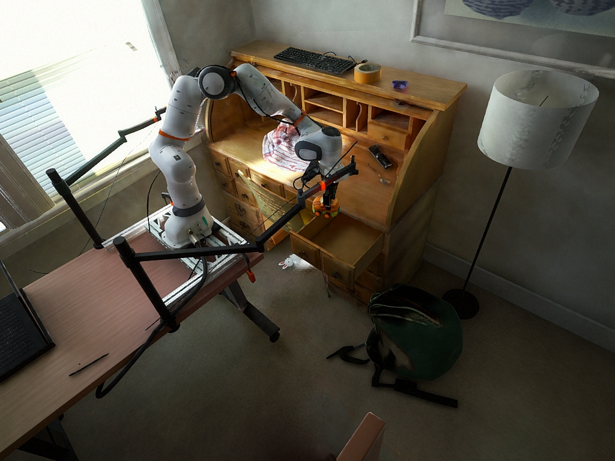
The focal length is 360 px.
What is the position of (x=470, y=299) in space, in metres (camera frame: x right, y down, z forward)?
(0.931, 0.393, 2.066)

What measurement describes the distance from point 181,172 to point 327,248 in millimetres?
741

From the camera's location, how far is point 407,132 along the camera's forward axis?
1.612 metres

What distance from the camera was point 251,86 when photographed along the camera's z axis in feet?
4.015

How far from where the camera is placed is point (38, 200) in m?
1.622

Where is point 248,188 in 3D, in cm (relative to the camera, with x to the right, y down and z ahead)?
(-35.0, -25.0, 213.9)

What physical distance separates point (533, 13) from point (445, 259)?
132.5 cm

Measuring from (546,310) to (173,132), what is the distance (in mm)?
2015

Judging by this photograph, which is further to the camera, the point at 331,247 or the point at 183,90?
the point at 331,247

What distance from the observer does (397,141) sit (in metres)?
1.654

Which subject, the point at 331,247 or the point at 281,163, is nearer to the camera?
the point at 331,247

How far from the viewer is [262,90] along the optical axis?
1.234 m

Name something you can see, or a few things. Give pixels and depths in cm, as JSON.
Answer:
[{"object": "dark green bag", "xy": [419, 335], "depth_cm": 159.3}, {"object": "wooden desk", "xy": [400, 107], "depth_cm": 150.2}, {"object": "orange toy car", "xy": [318, 210], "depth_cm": 154.0}, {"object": "black keyboard", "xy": [344, 66], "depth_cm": 167.1}]

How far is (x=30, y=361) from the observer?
120.8 cm

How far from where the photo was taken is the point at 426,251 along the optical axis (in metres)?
2.267

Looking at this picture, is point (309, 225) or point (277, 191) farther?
point (277, 191)

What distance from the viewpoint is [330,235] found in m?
1.750

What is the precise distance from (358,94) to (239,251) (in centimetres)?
96.5
